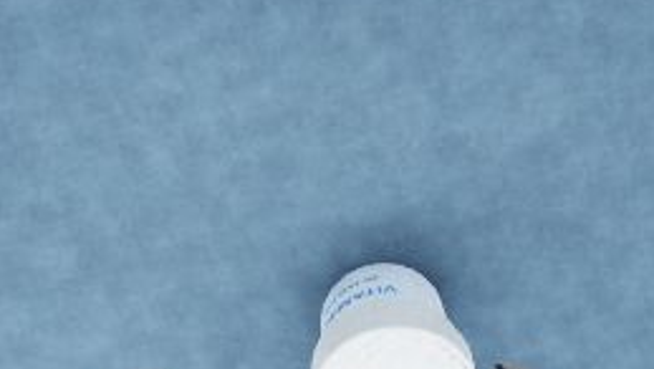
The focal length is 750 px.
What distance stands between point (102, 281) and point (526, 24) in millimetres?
181

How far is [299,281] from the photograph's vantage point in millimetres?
286

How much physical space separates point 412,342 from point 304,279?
0.201ft

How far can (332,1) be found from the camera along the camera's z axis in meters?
0.25

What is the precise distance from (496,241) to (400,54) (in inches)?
3.19

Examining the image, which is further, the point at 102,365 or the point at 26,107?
the point at 102,365

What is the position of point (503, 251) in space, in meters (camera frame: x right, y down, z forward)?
(0.067, 0.025, 0.282)

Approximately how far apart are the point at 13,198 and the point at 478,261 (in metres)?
0.17

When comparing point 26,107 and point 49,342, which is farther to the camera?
point 49,342

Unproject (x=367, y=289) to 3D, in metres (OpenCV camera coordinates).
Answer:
(0.014, 0.037, 0.266)

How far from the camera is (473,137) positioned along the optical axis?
0.871ft

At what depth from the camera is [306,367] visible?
30.1cm

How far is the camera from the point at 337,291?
0.28m

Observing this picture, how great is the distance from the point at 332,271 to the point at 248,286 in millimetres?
32

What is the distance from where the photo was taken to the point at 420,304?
9.87 inches

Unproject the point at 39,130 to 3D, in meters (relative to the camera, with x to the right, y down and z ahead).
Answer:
(-0.101, -0.019, 0.263)

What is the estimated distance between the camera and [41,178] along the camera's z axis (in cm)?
27.0

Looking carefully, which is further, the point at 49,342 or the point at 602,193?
the point at 49,342

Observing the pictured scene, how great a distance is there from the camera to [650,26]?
9.89 inches

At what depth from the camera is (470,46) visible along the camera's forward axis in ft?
0.83
